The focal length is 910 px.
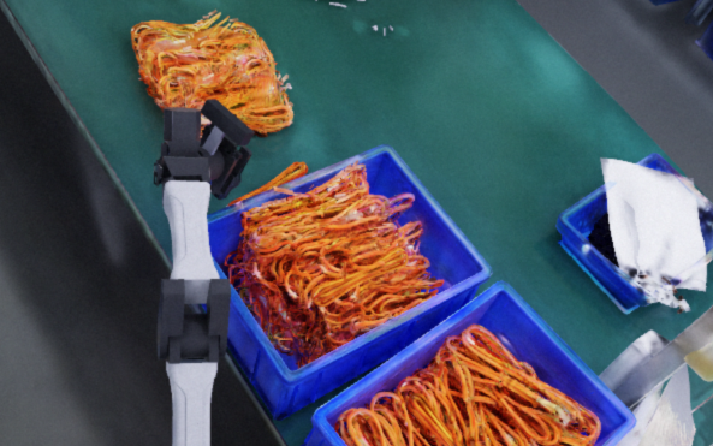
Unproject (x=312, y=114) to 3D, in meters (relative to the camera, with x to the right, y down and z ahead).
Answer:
(-0.092, -0.225, 1.883)

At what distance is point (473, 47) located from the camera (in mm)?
2128

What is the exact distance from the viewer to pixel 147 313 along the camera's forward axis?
2321 millimetres

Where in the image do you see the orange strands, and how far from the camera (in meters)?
(404, 393), 1.451 meters

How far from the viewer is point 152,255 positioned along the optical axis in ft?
7.947

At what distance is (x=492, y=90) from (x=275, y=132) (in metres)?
0.535

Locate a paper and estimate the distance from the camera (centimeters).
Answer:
[671,227], 185.6 centimeters

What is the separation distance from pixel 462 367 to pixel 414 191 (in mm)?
356

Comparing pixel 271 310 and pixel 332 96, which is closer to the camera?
pixel 271 310

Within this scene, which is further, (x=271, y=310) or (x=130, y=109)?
(x=130, y=109)

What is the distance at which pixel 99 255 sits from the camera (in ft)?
7.825

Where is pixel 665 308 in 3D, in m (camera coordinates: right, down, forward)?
(0.616, 0.170, 1.810)

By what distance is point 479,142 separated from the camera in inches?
76.89

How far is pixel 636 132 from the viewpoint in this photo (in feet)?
6.865

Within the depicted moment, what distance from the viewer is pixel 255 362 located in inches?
56.76

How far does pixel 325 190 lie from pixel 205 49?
0.428m

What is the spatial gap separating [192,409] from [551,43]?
138.6 centimetres

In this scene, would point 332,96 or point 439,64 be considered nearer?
point 332,96

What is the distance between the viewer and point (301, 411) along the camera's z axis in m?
1.495
